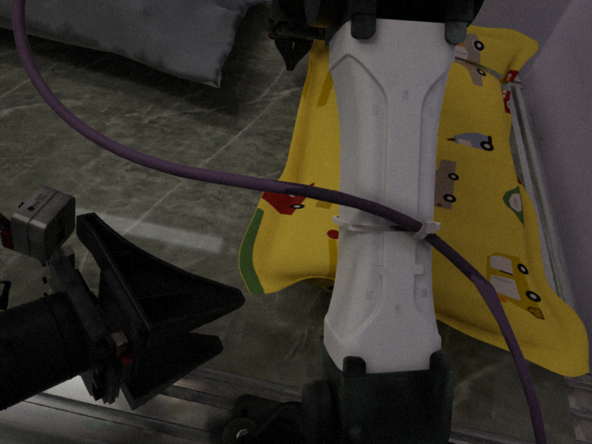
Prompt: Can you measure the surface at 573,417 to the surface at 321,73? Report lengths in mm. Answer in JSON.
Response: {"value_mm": 483}

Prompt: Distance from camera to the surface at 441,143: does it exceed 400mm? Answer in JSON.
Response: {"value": true}

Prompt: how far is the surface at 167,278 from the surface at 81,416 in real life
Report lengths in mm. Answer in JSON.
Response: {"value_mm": 169}

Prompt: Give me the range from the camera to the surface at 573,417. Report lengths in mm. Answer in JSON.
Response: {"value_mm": 433}

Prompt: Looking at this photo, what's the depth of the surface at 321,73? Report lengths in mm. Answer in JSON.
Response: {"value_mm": 567}

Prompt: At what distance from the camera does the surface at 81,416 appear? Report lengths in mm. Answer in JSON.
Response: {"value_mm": 364}

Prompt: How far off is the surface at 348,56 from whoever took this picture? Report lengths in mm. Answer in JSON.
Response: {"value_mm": 230}

